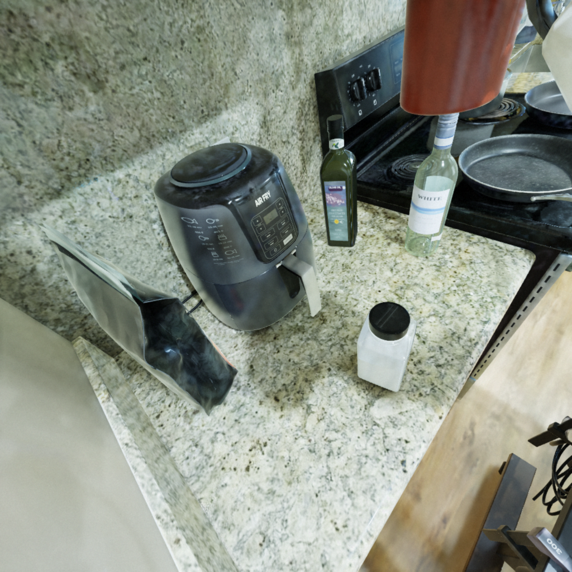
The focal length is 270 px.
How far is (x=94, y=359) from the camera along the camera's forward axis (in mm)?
531

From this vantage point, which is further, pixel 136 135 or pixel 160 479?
pixel 136 135

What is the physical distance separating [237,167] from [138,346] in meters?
0.301

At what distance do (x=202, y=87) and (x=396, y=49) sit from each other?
60.6cm

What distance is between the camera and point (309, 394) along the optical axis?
49.9cm

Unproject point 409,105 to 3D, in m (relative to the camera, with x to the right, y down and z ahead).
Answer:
(0.099, -0.144, 0.217)

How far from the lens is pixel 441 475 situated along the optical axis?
1.096 m

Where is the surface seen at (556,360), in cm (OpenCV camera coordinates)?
(127.4, 34.8, 127.9)

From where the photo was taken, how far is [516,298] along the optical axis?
704 millimetres

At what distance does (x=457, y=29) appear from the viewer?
170mm

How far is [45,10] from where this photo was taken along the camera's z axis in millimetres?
362

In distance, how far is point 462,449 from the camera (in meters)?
1.134

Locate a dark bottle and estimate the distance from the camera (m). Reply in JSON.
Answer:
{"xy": [344, 188], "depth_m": 0.601}

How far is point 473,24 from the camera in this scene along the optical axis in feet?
0.548

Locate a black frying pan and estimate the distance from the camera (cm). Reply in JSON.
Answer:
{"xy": [525, 169], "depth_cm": 69.0}

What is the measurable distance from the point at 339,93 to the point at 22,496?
0.875 m

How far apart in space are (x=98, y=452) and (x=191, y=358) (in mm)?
175

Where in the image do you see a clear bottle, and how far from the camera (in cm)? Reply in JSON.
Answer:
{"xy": [423, 243], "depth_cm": 62.5}

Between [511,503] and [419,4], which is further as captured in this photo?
[511,503]

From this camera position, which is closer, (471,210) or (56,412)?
(56,412)

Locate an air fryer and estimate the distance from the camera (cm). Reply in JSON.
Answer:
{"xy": [246, 193], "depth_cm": 40.6}
